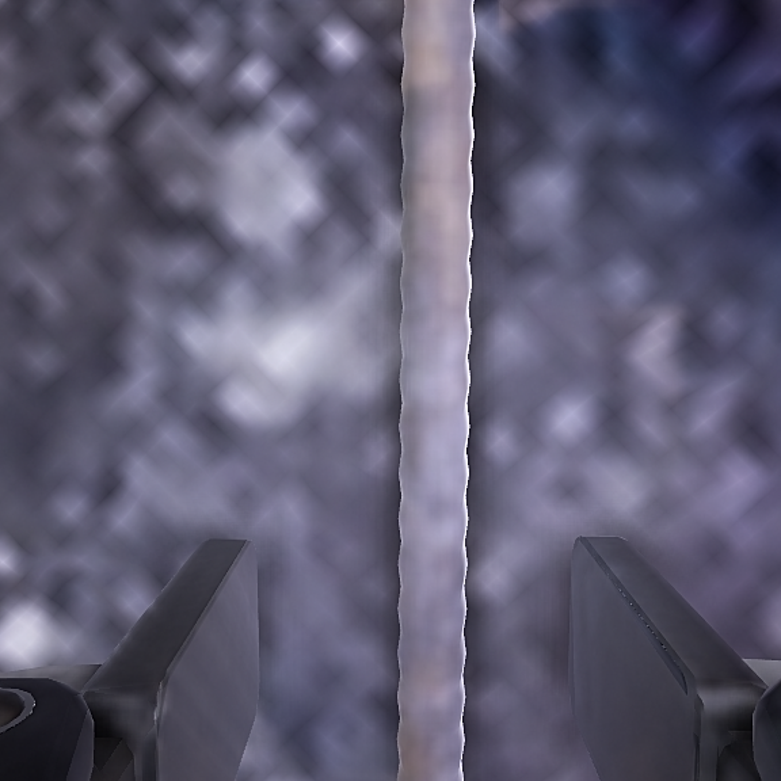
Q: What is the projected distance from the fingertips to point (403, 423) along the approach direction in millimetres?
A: 5
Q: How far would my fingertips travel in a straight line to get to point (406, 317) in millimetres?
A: 36
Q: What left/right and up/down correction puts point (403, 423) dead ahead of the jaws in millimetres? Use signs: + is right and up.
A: -1, 22
